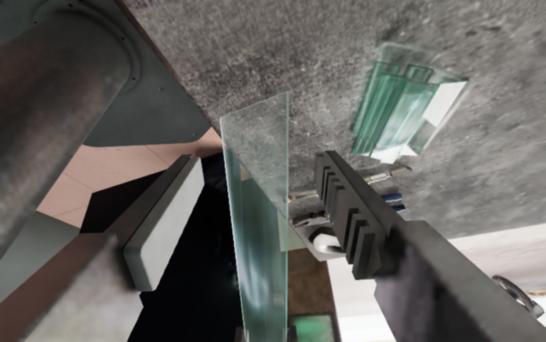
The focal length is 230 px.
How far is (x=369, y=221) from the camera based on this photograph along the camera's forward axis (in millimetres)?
45

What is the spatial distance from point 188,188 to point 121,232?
0.024 m

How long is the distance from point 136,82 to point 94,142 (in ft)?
0.956

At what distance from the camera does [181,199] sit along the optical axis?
0.197ft

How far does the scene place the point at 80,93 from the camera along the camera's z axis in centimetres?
37.5

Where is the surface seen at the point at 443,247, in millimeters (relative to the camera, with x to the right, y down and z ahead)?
(25, 11, 34)

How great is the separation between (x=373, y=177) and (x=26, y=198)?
45.1cm

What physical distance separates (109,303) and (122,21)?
607 millimetres

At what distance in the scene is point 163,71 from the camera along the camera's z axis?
549 mm

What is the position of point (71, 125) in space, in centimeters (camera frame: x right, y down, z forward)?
(-31.0, -7.0, 35.4)

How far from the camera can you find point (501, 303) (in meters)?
0.026

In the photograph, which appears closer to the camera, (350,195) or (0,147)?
(350,195)

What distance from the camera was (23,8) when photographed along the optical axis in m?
0.443

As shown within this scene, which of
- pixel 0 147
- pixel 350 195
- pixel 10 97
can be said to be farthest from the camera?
pixel 10 97

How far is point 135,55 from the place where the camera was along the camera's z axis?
0.507 m

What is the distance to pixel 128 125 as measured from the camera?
2.188 feet

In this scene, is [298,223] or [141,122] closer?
[298,223]
